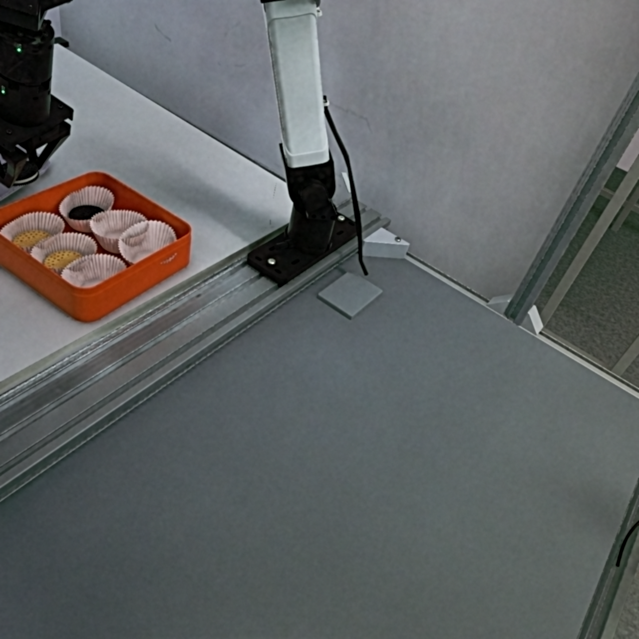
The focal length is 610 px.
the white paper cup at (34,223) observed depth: 79.5 centimeters
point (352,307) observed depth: 84.9 centimeters
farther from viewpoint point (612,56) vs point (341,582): point (612,56)
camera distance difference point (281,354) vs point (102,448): 14.5 centimeters
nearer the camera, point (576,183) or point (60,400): point (60,400)
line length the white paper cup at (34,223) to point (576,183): 70.3 centimeters
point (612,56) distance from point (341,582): 65.1 centimeters
